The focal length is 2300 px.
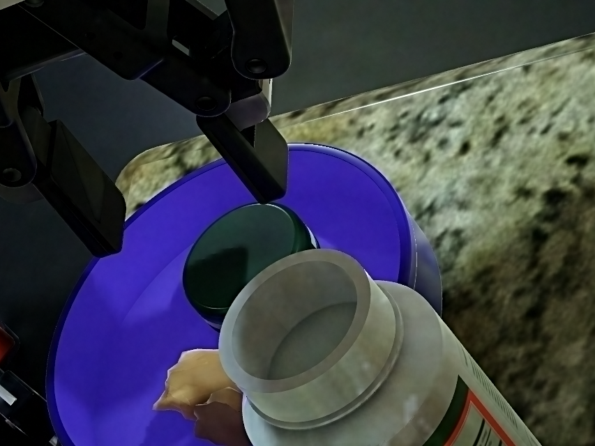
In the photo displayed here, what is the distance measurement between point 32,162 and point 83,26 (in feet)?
0.188

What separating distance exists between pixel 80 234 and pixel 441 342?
0.503ft

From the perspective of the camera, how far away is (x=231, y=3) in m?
0.558

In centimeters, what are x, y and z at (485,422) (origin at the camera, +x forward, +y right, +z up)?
(51.6, 4.2, -4.5)

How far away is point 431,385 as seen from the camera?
0.499 m

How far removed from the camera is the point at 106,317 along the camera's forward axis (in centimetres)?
67.5

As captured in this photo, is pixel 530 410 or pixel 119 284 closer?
pixel 530 410

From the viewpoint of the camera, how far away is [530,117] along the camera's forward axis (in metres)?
0.652

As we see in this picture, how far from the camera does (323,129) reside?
0.692m

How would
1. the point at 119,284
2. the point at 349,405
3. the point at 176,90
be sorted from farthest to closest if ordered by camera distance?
the point at 119,284 > the point at 176,90 > the point at 349,405

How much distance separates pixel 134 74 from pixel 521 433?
0.431 ft

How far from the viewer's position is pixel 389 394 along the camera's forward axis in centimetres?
49.7

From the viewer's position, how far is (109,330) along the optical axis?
26.63 inches

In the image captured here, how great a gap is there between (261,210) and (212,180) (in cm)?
2.0

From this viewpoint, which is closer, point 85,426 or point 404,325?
point 404,325

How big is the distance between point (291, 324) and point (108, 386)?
0.513ft

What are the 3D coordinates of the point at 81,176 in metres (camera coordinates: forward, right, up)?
(0.626, -0.059, 0.013)

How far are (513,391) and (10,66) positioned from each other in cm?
15.3

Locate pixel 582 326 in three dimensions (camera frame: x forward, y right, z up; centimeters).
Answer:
(59.7, 7.4, -2.7)

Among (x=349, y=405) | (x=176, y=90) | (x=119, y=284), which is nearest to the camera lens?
(x=349, y=405)

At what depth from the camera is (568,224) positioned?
62.0 cm

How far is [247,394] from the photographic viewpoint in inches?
19.58
